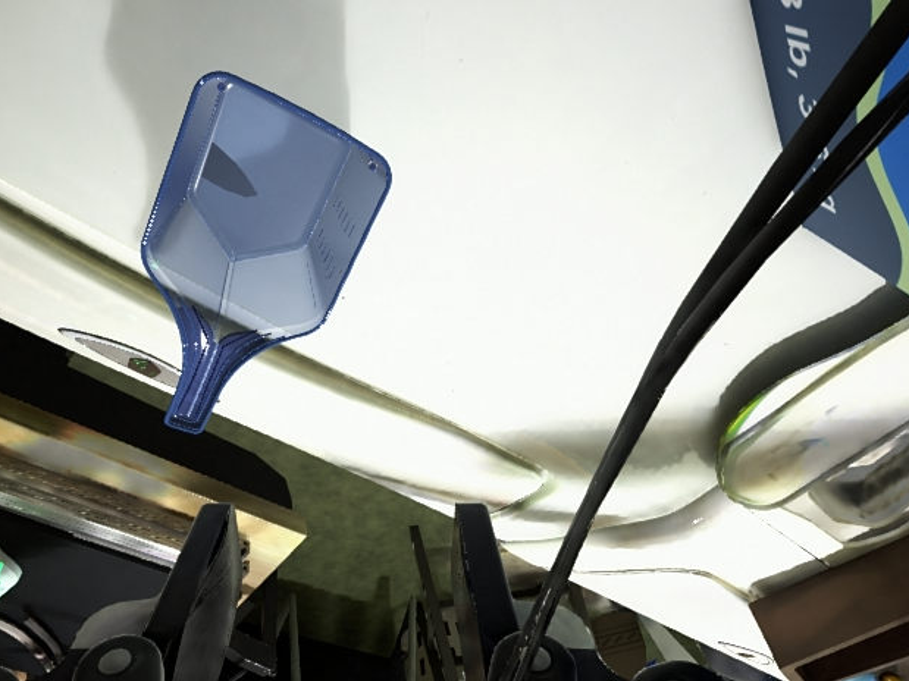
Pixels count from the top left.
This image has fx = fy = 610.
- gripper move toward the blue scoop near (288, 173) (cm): left: 3.1, up: 6.1 and forward: 16.1
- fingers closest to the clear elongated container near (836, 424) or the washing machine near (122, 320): washing machine
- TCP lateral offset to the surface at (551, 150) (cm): right: 7.9
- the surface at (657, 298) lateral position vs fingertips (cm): right: 14.6
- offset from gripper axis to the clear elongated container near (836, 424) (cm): right: 27.3 and down: 8.0
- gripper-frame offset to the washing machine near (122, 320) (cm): left: 12.5, down: 1.2 and forward: 19.2
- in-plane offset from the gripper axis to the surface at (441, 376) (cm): right: 3.9 and down: 4.2
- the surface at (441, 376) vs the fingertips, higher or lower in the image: higher
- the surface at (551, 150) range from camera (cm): 25.8
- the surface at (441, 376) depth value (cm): 32.7
